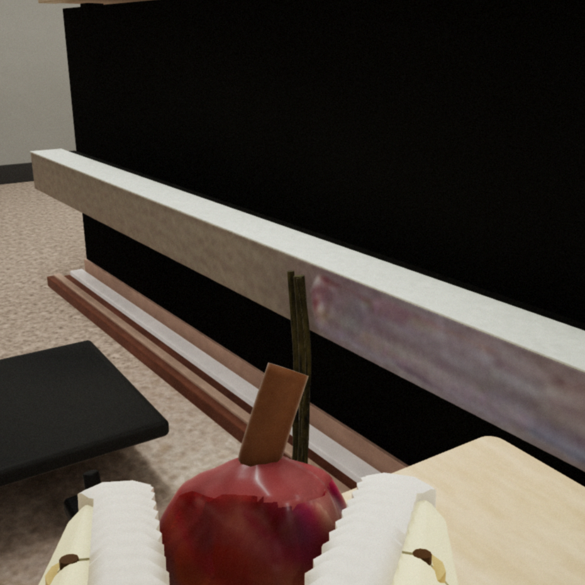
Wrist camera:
Depth-wise, how much farther is the spot at pixel (271, 52) than the spot at pixel (520, 435)?
(A) 0.27 m (B) 0.46 m
-> (B)
Range to the spot at pixel (402, 29)?
(A) 0.98 m (B) 0.53 m (C) 1.83 m
-> (A)
What is the depth value of the spot at pixel (138, 41)?
(A) 3.02 m (B) 1.65 m
-> (B)
Estimate depth: the spot at pixel (553, 96).
(A) 0.40 m (B) 0.19 m (C) 0.82 m
-> (C)
